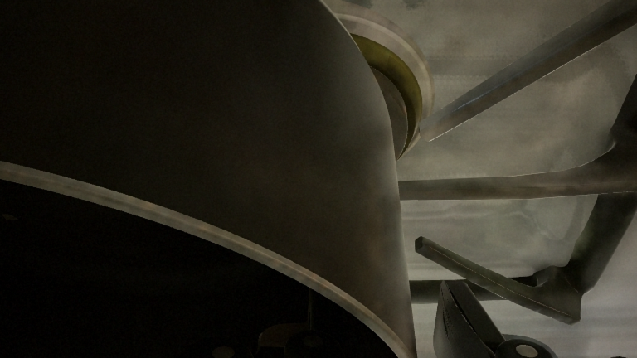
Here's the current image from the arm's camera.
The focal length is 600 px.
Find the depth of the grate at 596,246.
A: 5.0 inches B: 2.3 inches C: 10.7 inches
C
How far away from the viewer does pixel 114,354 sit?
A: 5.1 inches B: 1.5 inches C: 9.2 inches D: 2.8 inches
C
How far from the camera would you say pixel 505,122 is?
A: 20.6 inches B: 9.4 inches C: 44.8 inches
B
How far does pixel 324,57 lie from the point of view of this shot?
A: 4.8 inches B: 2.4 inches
A
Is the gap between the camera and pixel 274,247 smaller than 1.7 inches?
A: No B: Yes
A
